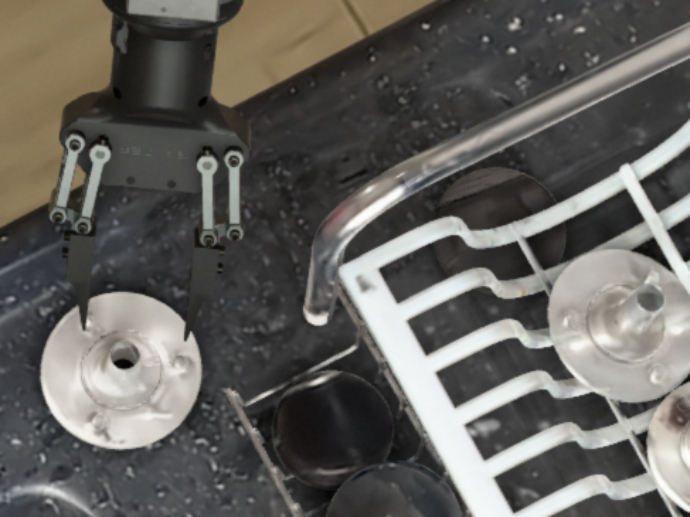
Say the depth of the point at (x=183, y=180). I need it in m.
1.74
What's the depth to the small black disc at (x=310, y=445), in m?
1.81
How far is the point at (x=159, y=94) to the small black disc at (x=310, y=445), in m?
0.21
What distance separates the point at (x=159, y=94) from the camera, in m?
1.71
How far into the scene is the point at (x=537, y=340), counting from the camera, in m?
1.81
How far from the point at (x=295, y=442) is the point at (x=183, y=180), in m?
0.15
What's the camera depth reading for the point at (x=295, y=442), in m?
1.81
Determine the distance from the point at (x=63, y=340) to the point at (x=537, y=340). I need it in m.
0.24
